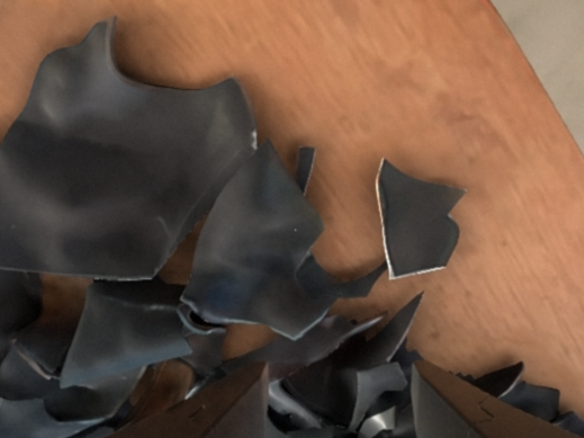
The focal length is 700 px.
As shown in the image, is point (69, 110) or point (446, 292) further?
point (446, 292)

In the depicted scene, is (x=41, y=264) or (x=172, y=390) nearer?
(x=41, y=264)

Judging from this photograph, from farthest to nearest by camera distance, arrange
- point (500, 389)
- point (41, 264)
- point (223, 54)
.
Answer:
point (500, 389)
point (41, 264)
point (223, 54)

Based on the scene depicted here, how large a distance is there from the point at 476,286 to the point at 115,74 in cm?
15.4

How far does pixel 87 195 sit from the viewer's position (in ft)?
0.818

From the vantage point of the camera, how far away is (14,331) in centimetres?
28.1

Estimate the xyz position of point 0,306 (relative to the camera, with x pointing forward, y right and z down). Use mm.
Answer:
(278, -113, 35)

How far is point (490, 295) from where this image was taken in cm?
27.3

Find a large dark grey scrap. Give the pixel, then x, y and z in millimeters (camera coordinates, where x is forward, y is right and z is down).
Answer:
(97, 146), at (255, -68, -25)

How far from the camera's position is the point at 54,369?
0.271 meters

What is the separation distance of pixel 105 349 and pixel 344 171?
0.113 meters

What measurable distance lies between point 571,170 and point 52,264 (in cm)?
19.2

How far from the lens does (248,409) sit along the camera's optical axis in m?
0.155

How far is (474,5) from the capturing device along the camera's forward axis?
22.8 centimetres

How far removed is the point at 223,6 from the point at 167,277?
0.106 meters

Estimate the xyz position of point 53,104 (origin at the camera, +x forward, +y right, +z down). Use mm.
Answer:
(244, -80, -38)

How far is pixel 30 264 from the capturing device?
0.262m

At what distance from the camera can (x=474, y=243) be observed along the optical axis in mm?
264
